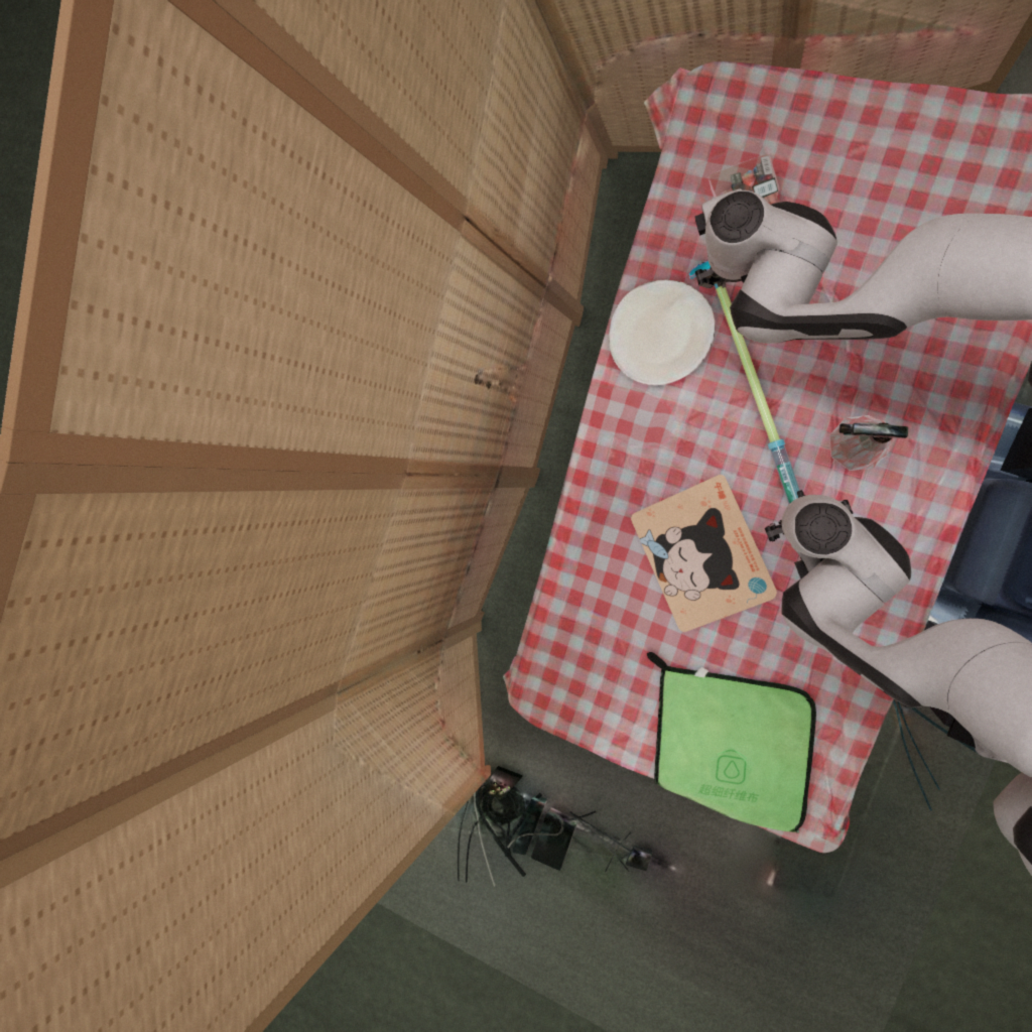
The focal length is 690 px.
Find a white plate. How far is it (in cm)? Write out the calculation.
Pixel: (678, 340)
Endpoints: (608, 332), (714, 332)
Apparent span = 714 - 608 = 106 px
Physical span ≈ 20.6 cm
Distance = focal length * physical span / apparent span = 690 * 20.6 / 106 = 134.1 cm
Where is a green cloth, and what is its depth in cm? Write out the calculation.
Pixel: (719, 752)
Endpoints: (708, 808), (740, 677)
Apparent span = sqrt((740 - 708)^2 + (808 - 677)^2) = 135 px
Physical span ≈ 27.5 cm
Distance = focal length * physical span / apparent span = 690 * 27.5 / 135 = 140.6 cm
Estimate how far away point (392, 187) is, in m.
1.080
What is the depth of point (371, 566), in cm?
140.4
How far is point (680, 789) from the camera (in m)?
1.398
